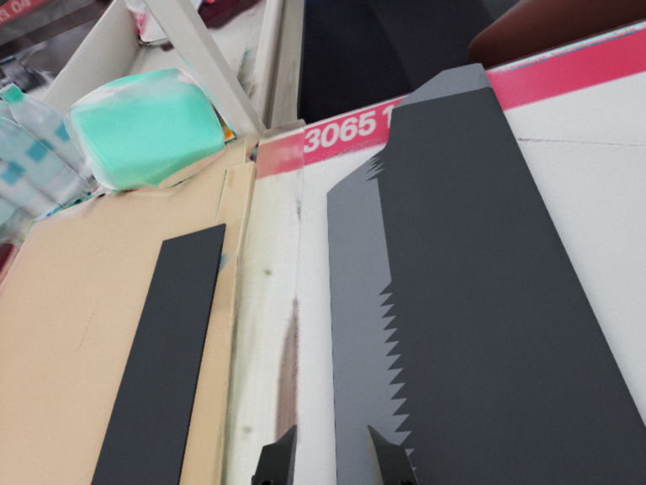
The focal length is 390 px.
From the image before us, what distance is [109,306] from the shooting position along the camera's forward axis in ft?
1.342

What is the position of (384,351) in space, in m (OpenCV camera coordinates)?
(0.042, 0.074, 0.264)

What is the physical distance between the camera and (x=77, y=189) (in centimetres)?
73.0

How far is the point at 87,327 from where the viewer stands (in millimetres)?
404

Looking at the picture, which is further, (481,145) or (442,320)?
(481,145)

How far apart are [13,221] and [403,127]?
690mm

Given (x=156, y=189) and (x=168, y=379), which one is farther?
(x=156, y=189)

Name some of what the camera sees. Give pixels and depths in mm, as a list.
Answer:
- black band (188, 289): 369 mm
- green tissue pack (154, 130): 447 mm

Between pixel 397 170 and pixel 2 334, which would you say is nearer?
pixel 397 170

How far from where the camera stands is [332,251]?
0.333 metres

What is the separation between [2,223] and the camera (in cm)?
66.7

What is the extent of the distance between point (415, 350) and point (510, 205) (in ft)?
0.452

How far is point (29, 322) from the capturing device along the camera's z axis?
44.8 centimetres

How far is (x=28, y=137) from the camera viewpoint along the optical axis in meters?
0.657

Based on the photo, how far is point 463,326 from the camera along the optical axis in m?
0.253

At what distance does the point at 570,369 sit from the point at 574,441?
0.127ft

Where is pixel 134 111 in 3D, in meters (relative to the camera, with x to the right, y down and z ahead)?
(-0.210, -0.145, 0.432)

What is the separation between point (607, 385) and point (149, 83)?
1.616 feet
